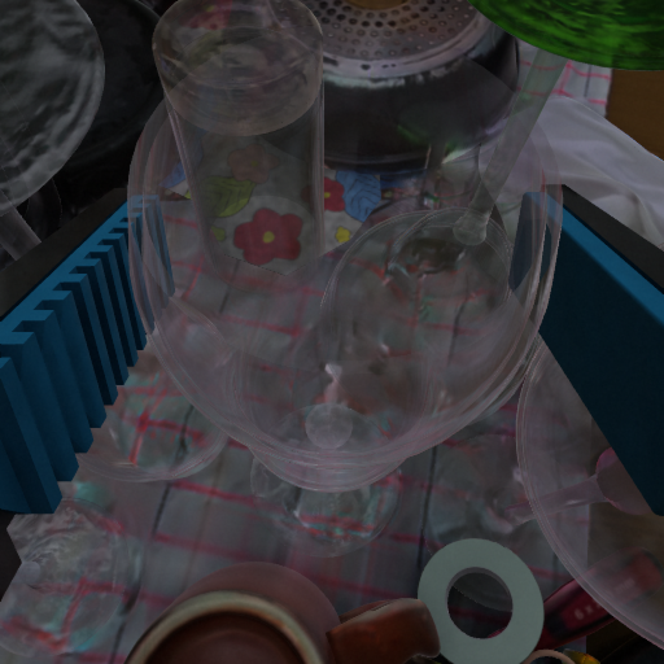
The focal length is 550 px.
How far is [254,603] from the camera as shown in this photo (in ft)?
0.51

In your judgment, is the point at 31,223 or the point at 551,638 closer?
the point at 551,638

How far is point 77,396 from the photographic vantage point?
5.5cm

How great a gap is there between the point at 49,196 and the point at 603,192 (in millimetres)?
267

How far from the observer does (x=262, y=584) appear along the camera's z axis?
0.576 feet

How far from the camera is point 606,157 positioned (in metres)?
0.33

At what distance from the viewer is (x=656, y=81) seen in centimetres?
38.7

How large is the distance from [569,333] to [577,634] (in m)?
0.22

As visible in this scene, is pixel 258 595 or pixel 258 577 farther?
pixel 258 577

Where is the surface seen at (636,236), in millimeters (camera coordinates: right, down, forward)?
(36, -11, 65)

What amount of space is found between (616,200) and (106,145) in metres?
0.27

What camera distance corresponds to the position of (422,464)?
26.9 centimetres

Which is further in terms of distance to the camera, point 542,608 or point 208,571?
point 208,571

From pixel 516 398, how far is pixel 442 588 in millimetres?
104

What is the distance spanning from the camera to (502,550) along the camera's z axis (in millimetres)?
234

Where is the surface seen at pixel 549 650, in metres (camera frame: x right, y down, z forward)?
(0.087, 0.128, 0.220)

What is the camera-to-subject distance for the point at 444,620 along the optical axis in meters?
0.23
